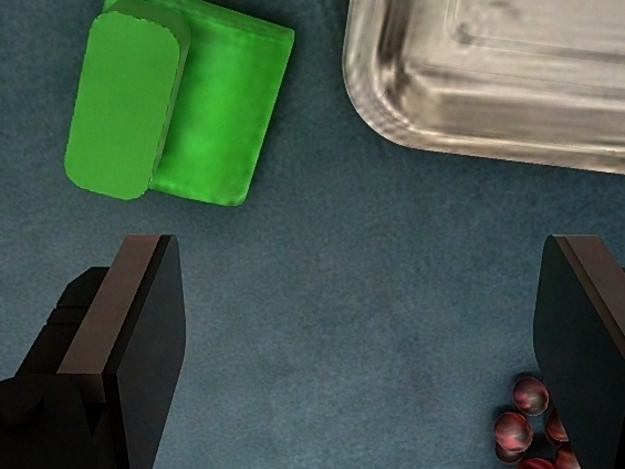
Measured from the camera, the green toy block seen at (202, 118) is 28.4 centimeters away.
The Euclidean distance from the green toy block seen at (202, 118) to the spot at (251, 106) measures 1.7 centimeters.
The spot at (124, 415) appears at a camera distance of 9.3 centimeters.
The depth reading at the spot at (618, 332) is 9.5 centimeters.
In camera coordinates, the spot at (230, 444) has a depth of 38.2 centimeters.
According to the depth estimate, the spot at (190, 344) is 35.7 centimeters from the camera.
